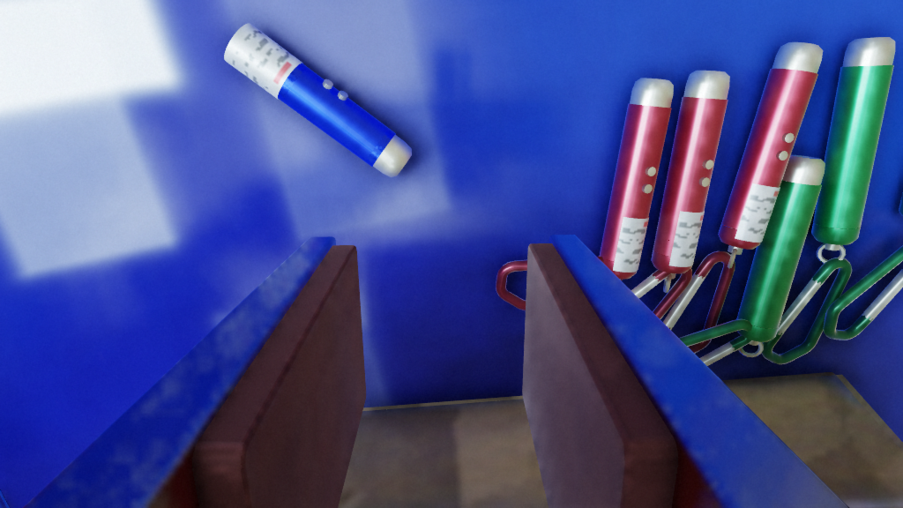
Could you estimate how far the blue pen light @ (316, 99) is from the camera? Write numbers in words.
six inches
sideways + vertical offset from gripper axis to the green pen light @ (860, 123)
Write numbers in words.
five inches right and one inch up
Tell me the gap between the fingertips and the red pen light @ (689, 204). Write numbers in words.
five inches
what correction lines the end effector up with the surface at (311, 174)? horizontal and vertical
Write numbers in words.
two inches left and zero inches up
